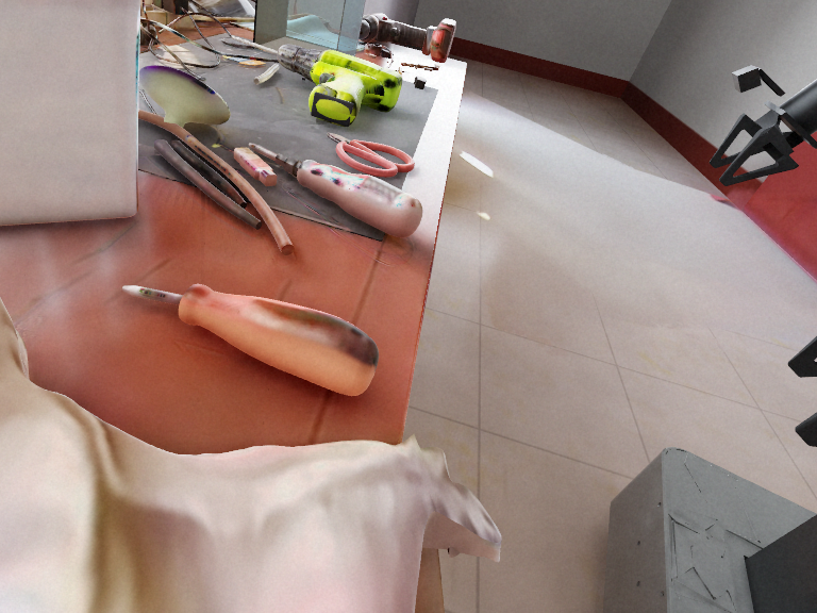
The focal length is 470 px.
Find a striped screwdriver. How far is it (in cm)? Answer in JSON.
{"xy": [392, 205], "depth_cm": 35.3}
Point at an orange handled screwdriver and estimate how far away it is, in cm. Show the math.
Location: (306, 346)
Edges: (240, 350), (261, 298)
Size in pixels = sqrt((261 - 240)^2 + (350 - 298)^2) = 56 px
Actual size ≈ 2.8 cm
Depth = focal length * actual size / size in pixels = 470 * 2.8 / 56 = 23.5 cm
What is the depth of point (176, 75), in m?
0.419
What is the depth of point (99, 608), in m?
0.125
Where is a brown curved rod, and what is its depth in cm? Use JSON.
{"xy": [174, 129], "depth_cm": 44.0}
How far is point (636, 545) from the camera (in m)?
0.842
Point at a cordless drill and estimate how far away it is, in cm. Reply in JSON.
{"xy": [437, 48], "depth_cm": 103.3}
